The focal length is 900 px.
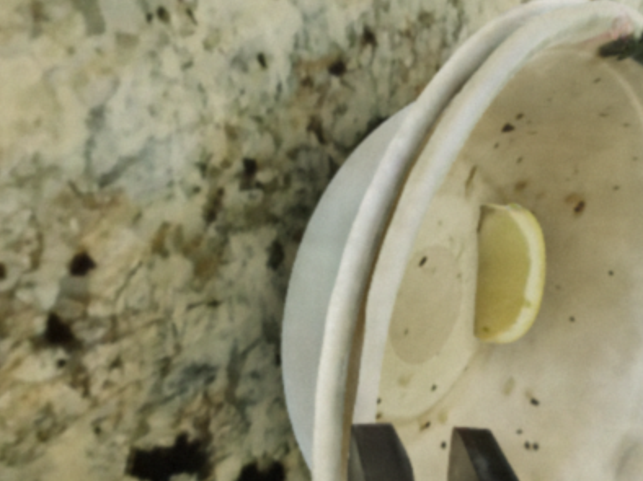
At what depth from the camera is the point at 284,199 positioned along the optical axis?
0.277 meters

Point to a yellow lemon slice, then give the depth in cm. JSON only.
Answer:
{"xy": [503, 310], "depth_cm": 34.0}

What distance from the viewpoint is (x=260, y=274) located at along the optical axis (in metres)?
0.275

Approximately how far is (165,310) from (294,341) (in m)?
0.038

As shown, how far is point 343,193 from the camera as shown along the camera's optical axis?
10.06 inches

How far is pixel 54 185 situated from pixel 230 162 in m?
0.057

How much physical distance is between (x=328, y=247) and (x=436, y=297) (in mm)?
86

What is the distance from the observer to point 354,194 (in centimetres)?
24.7

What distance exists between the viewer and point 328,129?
0.286 meters

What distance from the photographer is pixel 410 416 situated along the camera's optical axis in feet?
1.063

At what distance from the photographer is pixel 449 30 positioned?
0.323 meters

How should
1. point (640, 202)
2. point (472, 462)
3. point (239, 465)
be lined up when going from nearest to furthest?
point (472, 462)
point (239, 465)
point (640, 202)

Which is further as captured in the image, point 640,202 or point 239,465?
point 640,202

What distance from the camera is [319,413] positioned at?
0.708 feet

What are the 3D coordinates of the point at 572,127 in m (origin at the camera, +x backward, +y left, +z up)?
(-0.324, -0.088, 0.040)

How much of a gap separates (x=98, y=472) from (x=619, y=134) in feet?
0.687

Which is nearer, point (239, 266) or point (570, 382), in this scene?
point (239, 266)

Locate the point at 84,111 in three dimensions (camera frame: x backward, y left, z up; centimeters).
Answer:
(-22.0, 5.9, 3.2)
